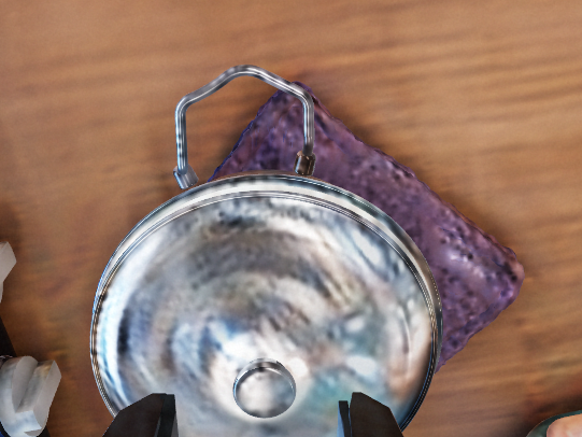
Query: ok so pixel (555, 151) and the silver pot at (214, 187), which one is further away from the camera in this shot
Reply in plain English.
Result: I'd go with pixel (555, 151).
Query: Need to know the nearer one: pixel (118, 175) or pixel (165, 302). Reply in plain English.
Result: Pixel (165, 302) is in front.
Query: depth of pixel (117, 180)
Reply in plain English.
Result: Close to 8.6 inches.
